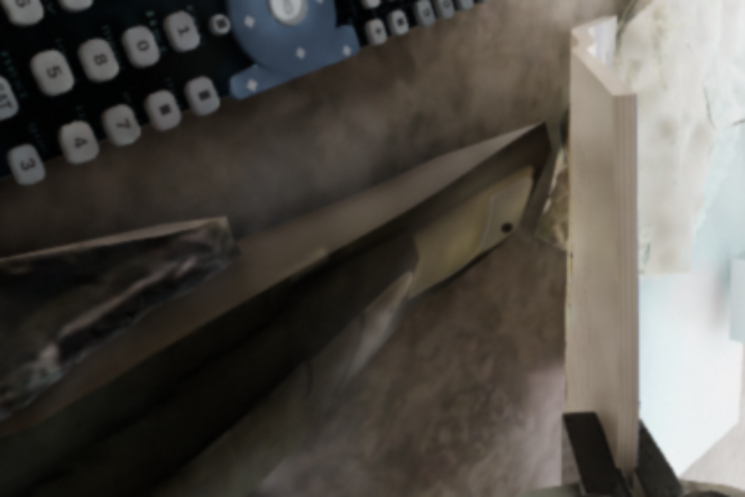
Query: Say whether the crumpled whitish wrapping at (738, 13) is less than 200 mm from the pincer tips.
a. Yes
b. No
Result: b. No
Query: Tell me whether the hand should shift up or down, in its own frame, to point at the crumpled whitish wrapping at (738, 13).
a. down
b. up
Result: b. up
